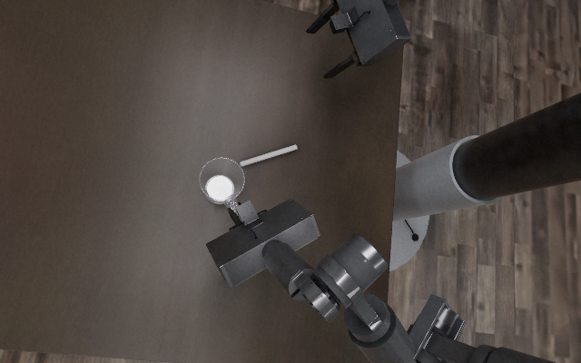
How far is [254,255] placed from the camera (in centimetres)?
59.6

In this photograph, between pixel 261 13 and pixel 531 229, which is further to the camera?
pixel 531 229

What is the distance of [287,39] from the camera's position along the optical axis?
37.66 inches

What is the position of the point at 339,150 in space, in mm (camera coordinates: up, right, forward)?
(74, 114, 934)

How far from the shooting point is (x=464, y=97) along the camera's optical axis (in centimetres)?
200.6

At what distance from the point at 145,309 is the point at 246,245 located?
1.025 ft

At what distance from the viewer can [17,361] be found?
4.447 feet

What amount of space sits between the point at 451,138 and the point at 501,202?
1.308 ft

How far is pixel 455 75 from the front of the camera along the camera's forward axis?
6.623ft

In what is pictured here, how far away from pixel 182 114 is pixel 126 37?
208mm

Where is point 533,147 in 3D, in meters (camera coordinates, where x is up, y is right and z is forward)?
(0.058, 0.412, 0.673)

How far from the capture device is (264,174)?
0.88 meters

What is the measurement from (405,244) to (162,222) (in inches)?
38.06

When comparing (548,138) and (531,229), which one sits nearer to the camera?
(548,138)

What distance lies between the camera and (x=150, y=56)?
869mm

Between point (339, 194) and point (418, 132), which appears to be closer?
point (339, 194)

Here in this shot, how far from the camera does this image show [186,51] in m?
0.89
